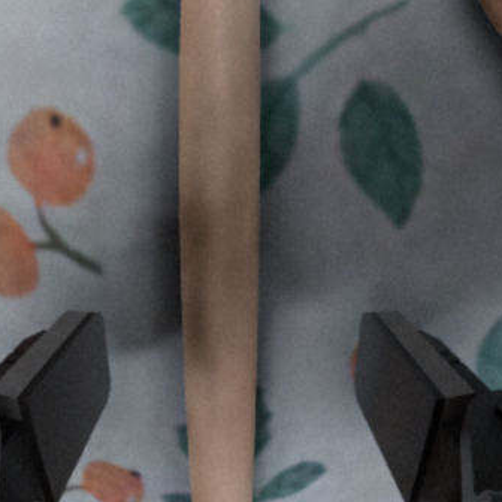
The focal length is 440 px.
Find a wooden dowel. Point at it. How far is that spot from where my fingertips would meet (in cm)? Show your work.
Where the fingertips would meet: at (231, 362), depth ≈ 8.6 cm
Wooden dowel: at (221, 30), depth ≈ 8.0 cm
Forward = object depth − fingertip depth = 8.0 − 8.6 = -0.6 cm
Right of the fingertips ≈ -0.2 cm
Down from the fingertips ≈ -6.6 cm
Straight-line distance = √(forward² + right² + down²) = √((-0.6)² + (-0.2)² + (-6.6)²) = 6.6 cm
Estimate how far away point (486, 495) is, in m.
0.028
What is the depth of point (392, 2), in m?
0.095
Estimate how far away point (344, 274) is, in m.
0.102
